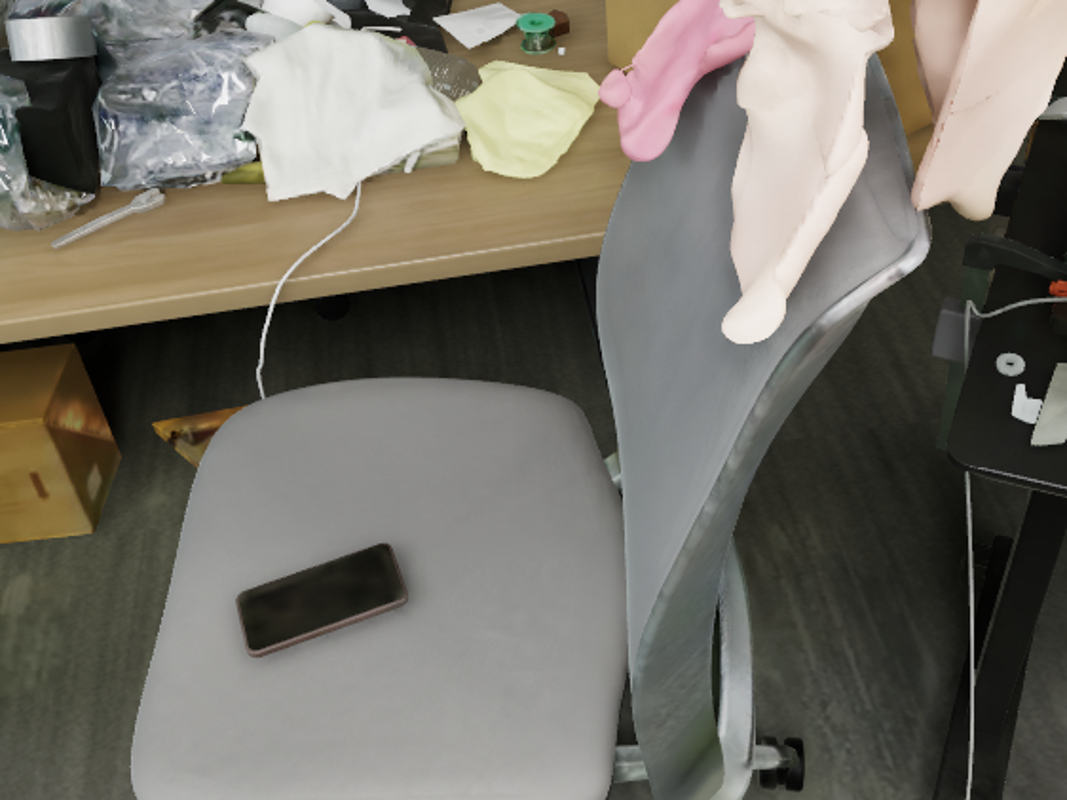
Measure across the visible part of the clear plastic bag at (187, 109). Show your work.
True size ≈ 17.3 cm
Endpoints: (94, 120), (250, 103)
Apparent size = √((250 - 94)² + (120 - 103)²) = 157 px
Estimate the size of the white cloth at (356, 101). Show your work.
True size ≈ 21.1 cm
Endpoints: (252, 136), (430, 77)
Apparent size = √((430 - 252)² + (136 - 77)²) = 188 px
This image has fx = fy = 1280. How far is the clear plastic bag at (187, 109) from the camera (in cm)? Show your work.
Distance from the camera = focal length × true size / apparent size = 1280 × 17.3 / 157 = 141.0 cm
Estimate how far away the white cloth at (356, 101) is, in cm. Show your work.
Distance from the camera = focal length × true size / apparent size = 1280 × 21.1 / 188 = 143.7 cm
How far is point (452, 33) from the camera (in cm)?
162.6
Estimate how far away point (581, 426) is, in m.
1.32
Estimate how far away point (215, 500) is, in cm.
130.4
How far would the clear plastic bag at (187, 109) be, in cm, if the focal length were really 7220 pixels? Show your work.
Distance from the camera = focal length × true size / apparent size = 7220 × 17.3 / 157 = 795.6 cm
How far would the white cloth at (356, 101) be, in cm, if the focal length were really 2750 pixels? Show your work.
Distance from the camera = focal length × true size / apparent size = 2750 × 21.1 / 188 = 308.6 cm
